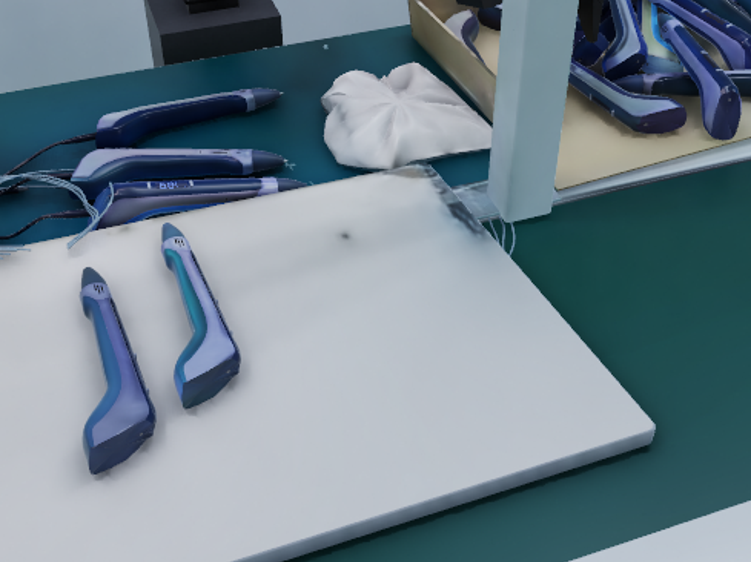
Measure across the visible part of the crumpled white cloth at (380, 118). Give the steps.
True size ≈ 13.6 cm
Endpoints: (325, 127), (469, 106)
Apparent size = √((469 - 325)² + (127 - 106)²) = 146 px
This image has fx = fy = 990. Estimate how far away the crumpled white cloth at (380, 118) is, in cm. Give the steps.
Depth = focal length · true size / apparent size = 990 · 13.6 / 146 = 92.2 cm
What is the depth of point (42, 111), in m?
0.97
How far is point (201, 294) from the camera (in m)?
0.70
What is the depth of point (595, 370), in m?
0.68
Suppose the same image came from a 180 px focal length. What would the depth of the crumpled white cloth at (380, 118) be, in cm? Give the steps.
Depth = focal length · true size / apparent size = 180 · 13.6 / 146 = 16.8 cm
